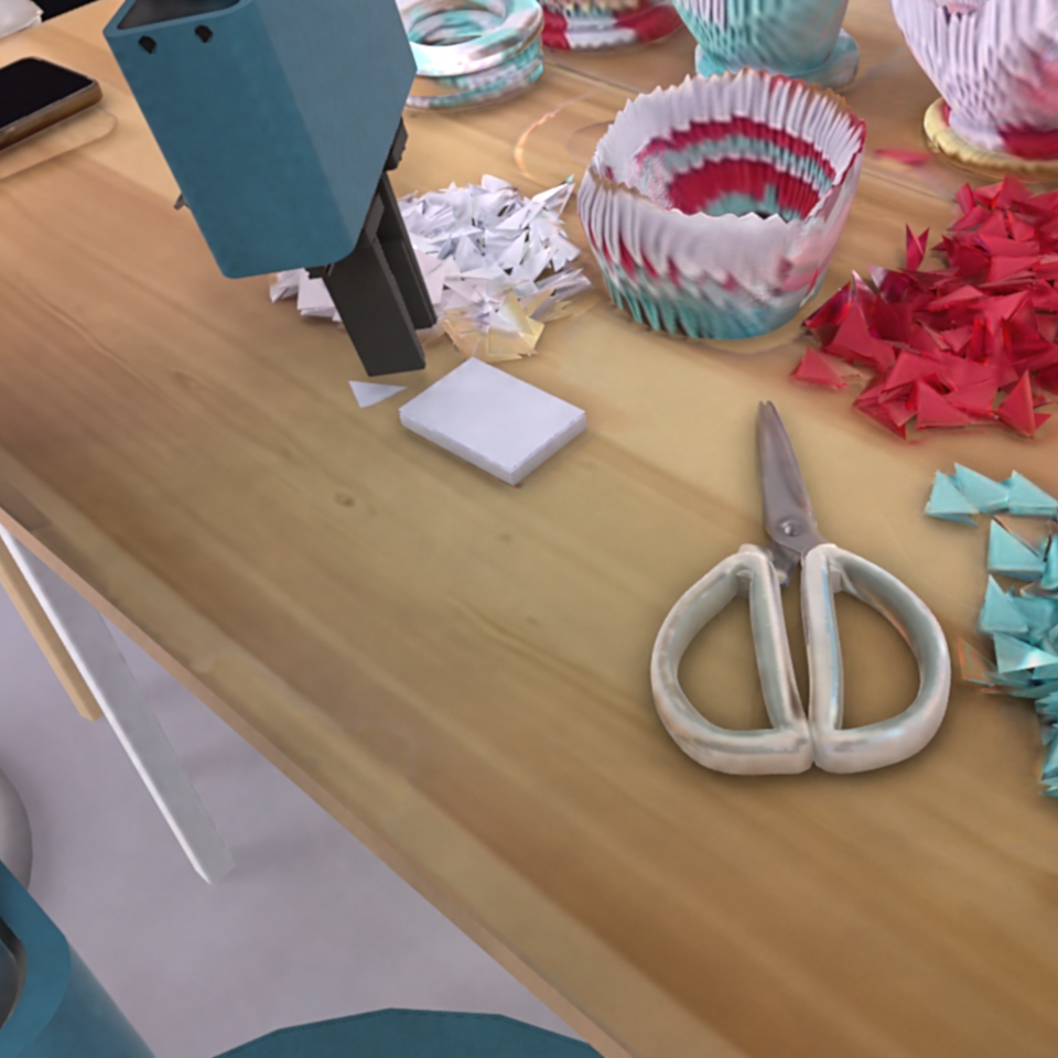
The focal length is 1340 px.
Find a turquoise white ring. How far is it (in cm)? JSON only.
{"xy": [513, 89], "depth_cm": 73.2}
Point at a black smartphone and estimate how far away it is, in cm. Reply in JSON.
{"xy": [47, 85], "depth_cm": 77.9}
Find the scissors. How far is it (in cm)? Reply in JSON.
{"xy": [785, 501], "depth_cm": 47.2}
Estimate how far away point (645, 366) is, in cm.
55.0
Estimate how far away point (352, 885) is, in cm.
124.4
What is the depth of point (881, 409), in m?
0.510
